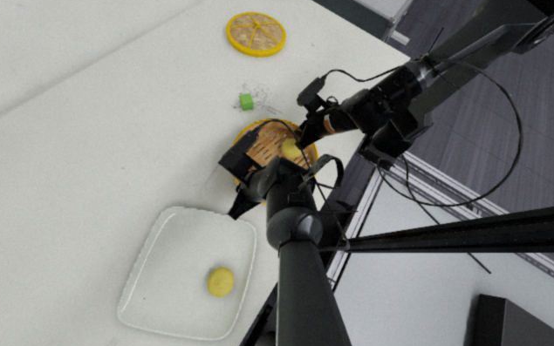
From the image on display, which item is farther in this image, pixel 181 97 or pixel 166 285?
pixel 181 97

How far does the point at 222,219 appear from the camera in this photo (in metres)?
0.521

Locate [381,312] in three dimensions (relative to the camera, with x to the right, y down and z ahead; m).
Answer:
(0.265, 0.345, 0.528)

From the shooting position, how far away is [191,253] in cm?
50.0

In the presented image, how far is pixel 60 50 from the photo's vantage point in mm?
581

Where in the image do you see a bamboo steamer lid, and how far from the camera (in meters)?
(252, 31), 0.722 meters

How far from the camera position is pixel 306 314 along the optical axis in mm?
137

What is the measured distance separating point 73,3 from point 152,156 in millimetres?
415

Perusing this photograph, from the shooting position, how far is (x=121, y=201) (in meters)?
0.533

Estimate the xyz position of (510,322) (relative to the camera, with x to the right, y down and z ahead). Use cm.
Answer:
(55.6, 35.3, 47.5)

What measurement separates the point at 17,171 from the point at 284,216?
690mm

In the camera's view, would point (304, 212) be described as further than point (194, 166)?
No

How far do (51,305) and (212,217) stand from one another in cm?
32.2

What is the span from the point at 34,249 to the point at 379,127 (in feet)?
2.380

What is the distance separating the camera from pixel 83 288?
47.2 cm

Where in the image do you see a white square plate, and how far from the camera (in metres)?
[209,243], 0.508 metres

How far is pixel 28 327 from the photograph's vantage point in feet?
1.467

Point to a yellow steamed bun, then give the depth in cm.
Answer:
(222, 274), 46.0 cm

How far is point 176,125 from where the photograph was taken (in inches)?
24.10

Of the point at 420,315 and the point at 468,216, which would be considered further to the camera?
the point at 468,216
